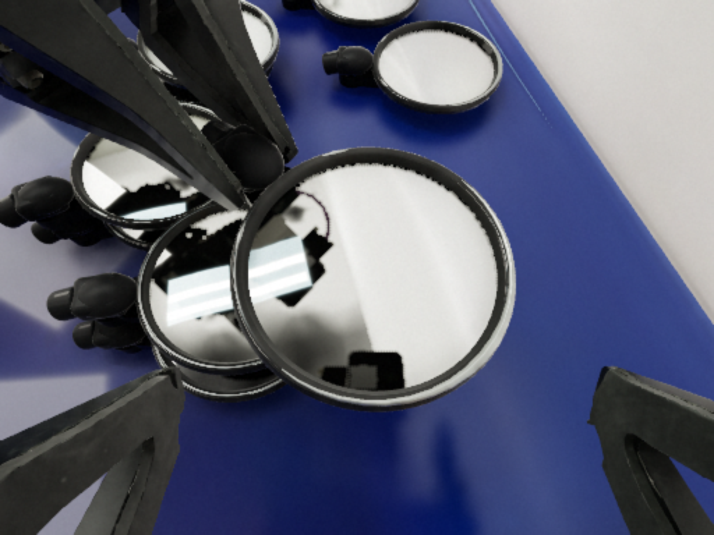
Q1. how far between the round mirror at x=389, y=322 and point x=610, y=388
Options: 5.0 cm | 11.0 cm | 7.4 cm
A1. 5.0 cm

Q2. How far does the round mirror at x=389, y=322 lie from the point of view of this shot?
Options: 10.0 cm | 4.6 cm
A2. 10.0 cm

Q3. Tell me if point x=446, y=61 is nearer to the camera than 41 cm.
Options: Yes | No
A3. Yes

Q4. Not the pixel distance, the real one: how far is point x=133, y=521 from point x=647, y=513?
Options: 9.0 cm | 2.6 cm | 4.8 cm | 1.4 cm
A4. 9.0 cm

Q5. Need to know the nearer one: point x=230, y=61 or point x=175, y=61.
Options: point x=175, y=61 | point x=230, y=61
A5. point x=230, y=61

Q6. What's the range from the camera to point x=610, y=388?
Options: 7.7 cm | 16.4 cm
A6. 7.7 cm

